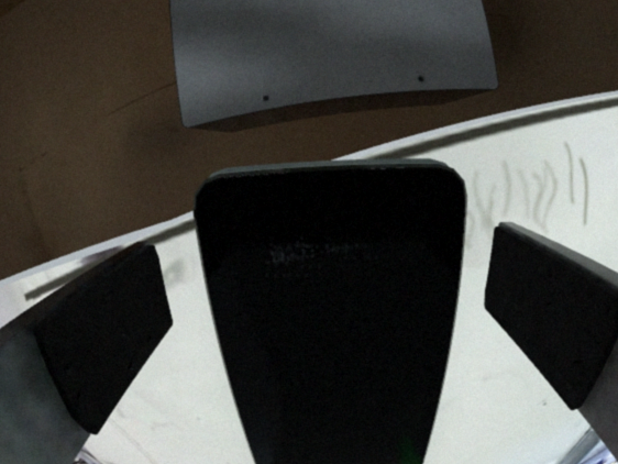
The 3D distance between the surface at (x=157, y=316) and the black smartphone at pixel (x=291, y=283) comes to four centimetres.
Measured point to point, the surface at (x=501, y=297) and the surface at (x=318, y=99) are forty-six centimetres apart.
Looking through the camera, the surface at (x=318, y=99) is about forty-seven centimetres away.
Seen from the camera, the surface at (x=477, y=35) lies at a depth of forty-two centimetres.
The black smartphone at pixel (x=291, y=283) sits nine centimetres from the camera.
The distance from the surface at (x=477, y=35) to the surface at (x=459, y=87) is eleven centimetres.
